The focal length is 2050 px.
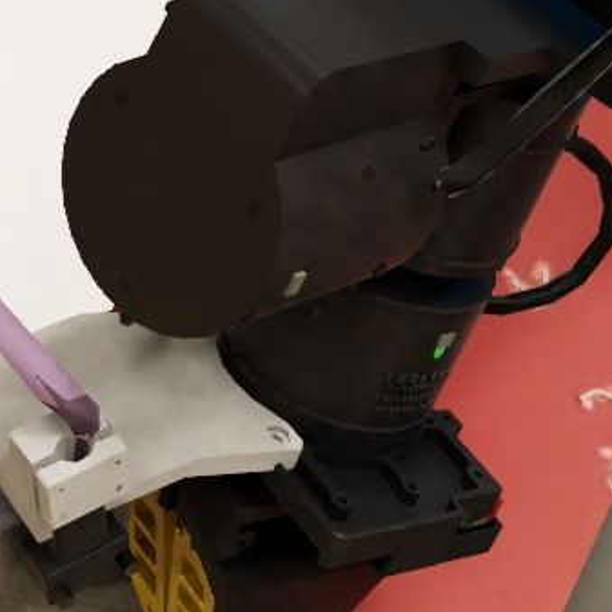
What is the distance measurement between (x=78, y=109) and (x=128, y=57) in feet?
0.92

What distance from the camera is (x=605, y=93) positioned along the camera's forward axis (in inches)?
16.86

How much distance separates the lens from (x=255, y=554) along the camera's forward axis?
1.675 feet

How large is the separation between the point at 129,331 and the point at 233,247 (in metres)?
0.11

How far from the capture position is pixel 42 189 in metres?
0.65

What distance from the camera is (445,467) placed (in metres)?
0.51

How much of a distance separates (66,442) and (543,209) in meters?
0.27

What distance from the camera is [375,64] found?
386mm

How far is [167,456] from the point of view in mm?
464

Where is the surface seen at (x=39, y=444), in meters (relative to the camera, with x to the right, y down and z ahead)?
(-0.057, 0.029, 0.436)

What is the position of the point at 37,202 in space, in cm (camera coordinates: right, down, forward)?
(-8.5, -3.3, 64.5)

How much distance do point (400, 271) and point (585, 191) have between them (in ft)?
0.69

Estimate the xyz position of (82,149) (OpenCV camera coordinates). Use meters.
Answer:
(-0.045, -0.031, 0.411)

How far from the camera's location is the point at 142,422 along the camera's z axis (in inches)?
18.54

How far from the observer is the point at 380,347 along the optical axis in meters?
0.48

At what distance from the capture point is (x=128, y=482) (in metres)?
0.44
